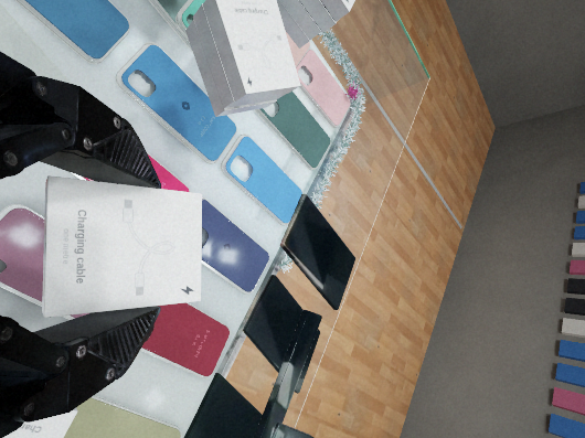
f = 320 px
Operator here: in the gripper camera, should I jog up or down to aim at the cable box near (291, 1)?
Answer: Up.
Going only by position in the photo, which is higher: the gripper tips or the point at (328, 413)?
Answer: The gripper tips.
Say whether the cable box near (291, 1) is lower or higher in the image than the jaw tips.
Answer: Higher.
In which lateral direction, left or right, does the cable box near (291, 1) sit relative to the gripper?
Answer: Right.
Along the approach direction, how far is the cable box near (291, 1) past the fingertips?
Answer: 140 millimeters.
